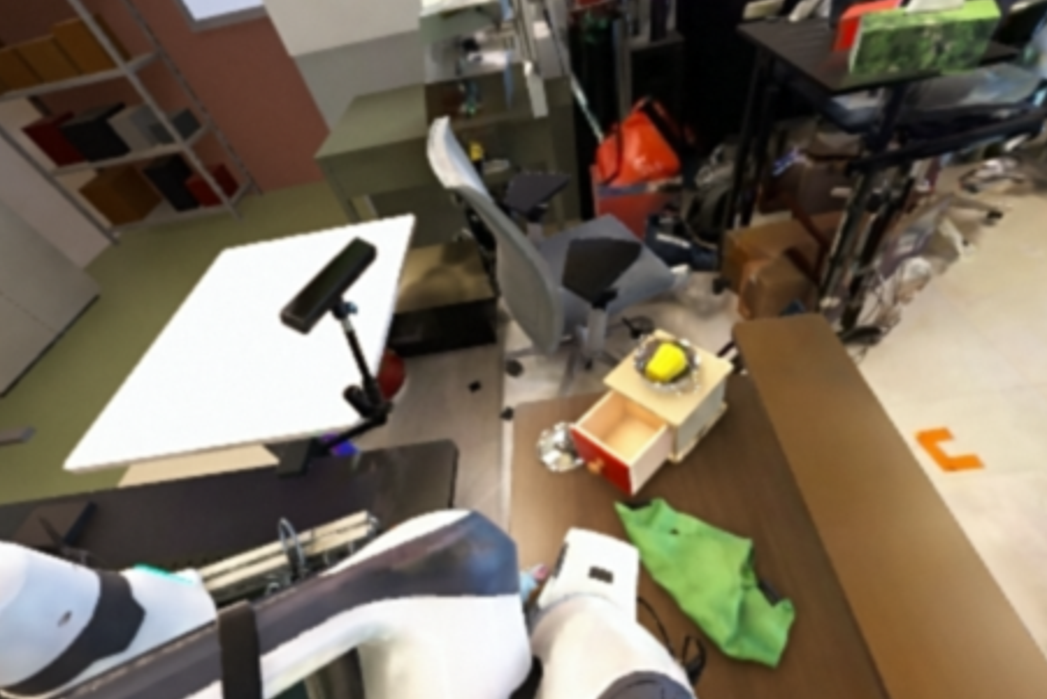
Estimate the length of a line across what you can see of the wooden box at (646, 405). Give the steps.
Actual size ≈ 18.3 cm
Endpoints: (610, 373), (692, 445)
Apparent size = √((692 − 610)² + (445 − 373)²) = 109 px
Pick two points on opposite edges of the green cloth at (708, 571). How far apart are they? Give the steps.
Actual size ≈ 12.4 cm
Endpoints: (678, 601), (743, 538)
Apparent size = √((743 − 678)² + (601 − 538)²) = 91 px
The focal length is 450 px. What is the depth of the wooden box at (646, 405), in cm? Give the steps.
Distance from the camera = focal length × actual size ÷ apparent size = 450 × 18.3 ÷ 109 = 75.6 cm
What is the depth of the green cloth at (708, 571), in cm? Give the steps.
Distance from the camera = focal length × actual size ÷ apparent size = 450 × 12.4 ÷ 91 = 61.3 cm
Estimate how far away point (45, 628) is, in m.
0.413
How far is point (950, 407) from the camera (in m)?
1.490
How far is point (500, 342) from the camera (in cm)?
203.3
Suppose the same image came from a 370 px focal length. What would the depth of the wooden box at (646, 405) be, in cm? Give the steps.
Distance from the camera = focal length × actual size ÷ apparent size = 370 × 18.3 ÷ 109 = 62.1 cm
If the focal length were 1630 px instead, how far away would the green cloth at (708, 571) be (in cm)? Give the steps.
Distance from the camera = focal length × actual size ÷ apparent size = 1630 × 12.4 ÷ 91 = 222.1 cm
